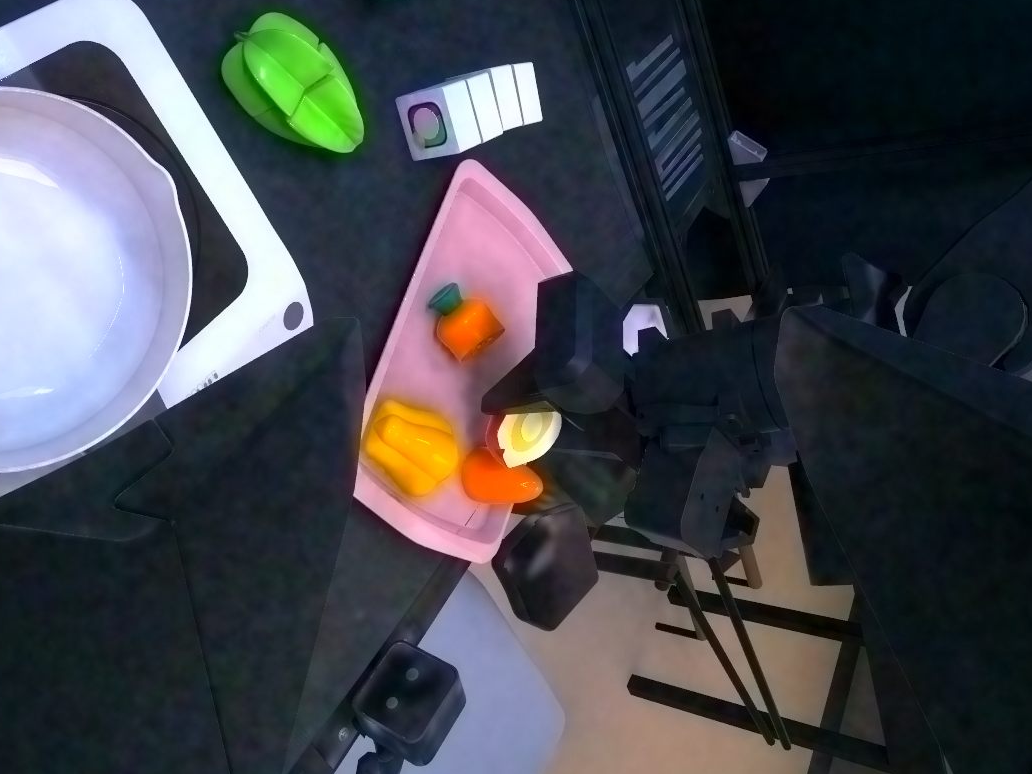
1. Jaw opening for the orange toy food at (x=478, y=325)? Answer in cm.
~3.4 centimeters
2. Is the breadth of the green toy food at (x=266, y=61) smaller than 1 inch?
No
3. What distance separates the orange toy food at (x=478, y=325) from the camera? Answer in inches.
~18.8 inches
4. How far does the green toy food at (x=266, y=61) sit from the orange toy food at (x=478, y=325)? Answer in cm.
~18.6 centimeters
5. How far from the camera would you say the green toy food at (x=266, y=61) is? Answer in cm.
~36.4 centimeters
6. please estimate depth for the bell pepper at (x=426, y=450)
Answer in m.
~0.456 meters
